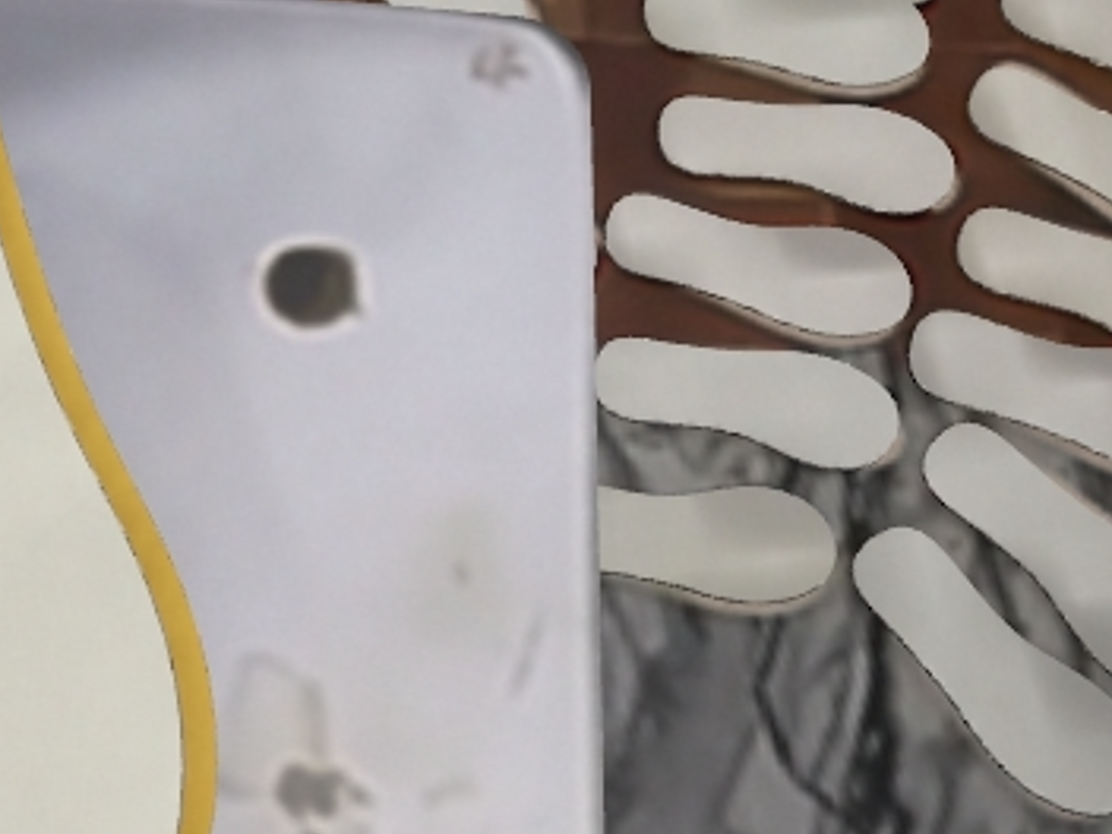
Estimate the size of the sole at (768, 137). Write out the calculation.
Actual size: about 18.3 cm
Opposite edges: (660, 115), (953, 176)
Apparent size = sqrt((953 - 660)^2 + (176 - 115)^2) = 299 px
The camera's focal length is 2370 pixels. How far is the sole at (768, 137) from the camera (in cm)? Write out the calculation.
Distance = focal length * actual size / apparent size = 2370 * 18.3 / 299 = 145.1 cm
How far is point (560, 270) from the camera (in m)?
0.481
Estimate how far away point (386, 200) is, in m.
0.482
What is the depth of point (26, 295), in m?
0.413
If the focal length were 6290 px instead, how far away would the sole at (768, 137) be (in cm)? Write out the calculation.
Distance = focal length * actual size / apparent size = 6290 * 18.3 / 299 = 385.0 cm
